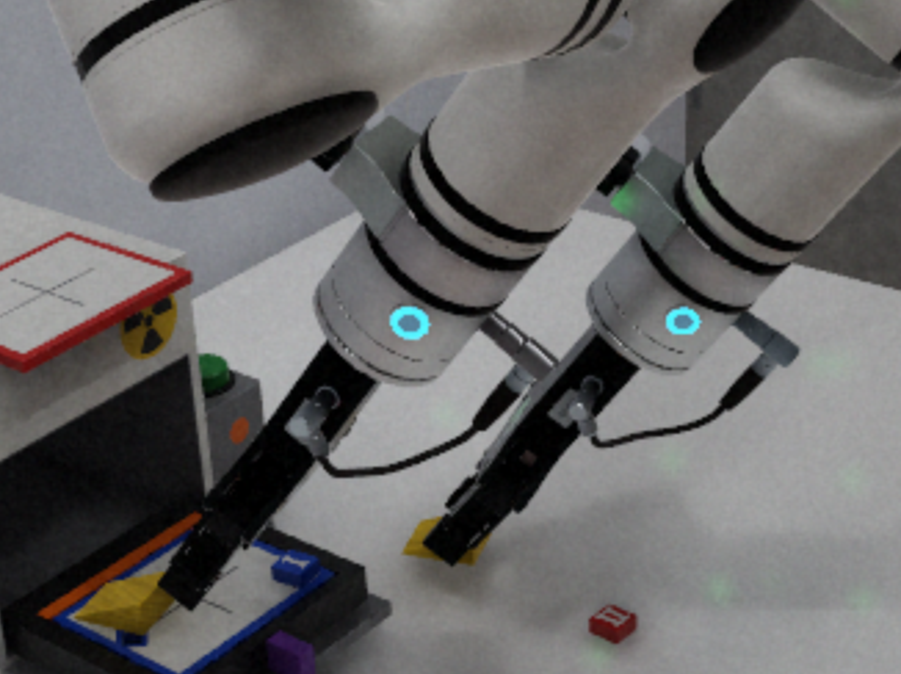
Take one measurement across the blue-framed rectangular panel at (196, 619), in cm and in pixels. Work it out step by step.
Real size: about 10.9 cm
Edges: (105, 648), (334, 576)
Size in the image = sqrt((334 - 105)^2 + (648 - 576)^2) = 240 px
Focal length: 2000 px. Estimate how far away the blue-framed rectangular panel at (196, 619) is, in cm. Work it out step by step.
Depth = focal length * real size / size in the image = 2000 * 10.9 / 240 = 90.8 cm
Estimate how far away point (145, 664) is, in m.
0.85
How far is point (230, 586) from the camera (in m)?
0.89
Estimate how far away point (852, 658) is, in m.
0.88
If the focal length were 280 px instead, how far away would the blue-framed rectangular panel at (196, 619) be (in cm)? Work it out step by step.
Depth = focal length * real size / size in the image = 280 * 10.9 / 240 = 12.7 cm
